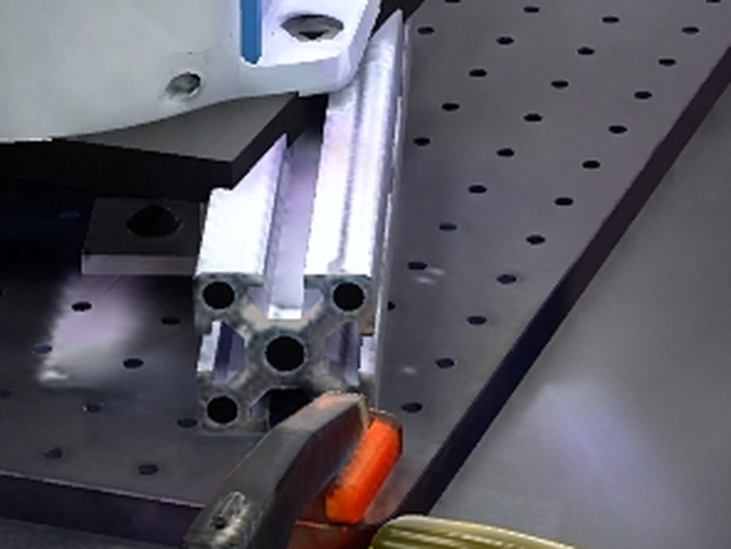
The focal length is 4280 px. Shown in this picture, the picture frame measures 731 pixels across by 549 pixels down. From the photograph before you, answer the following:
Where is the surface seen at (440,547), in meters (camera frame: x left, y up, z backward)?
(-0.010, -0.035, -0.549)

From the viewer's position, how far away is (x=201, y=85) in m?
1.12

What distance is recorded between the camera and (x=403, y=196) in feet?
3.91

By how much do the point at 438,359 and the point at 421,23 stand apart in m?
0.22

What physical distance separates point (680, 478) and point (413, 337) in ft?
0.28

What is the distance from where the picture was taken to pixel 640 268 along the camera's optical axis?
3.871 feet

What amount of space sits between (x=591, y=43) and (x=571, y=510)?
10.29 inches

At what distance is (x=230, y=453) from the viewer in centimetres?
106.1

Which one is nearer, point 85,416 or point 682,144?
point 85,416

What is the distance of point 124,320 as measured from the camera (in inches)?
44.39

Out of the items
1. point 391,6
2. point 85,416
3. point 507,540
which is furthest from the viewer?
point 391,6

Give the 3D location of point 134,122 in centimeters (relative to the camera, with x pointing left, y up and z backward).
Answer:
(6.0, 3.9, -111.2)

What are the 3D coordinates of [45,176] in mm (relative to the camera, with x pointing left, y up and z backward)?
(83, 25, -1112)

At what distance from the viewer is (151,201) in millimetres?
1178

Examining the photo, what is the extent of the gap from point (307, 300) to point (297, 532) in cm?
6.3

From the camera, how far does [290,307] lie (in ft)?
3.48

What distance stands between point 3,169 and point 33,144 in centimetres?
1.2

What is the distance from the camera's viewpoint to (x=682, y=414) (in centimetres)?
110.4

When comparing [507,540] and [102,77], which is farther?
[102,77]

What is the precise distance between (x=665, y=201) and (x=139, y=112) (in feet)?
0.59

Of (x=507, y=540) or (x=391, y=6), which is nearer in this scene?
(x=507, y=540)

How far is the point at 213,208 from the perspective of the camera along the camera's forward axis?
42.70 inches

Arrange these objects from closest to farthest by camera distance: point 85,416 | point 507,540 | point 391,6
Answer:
point 507,540 < point 85,416 < point 391,6
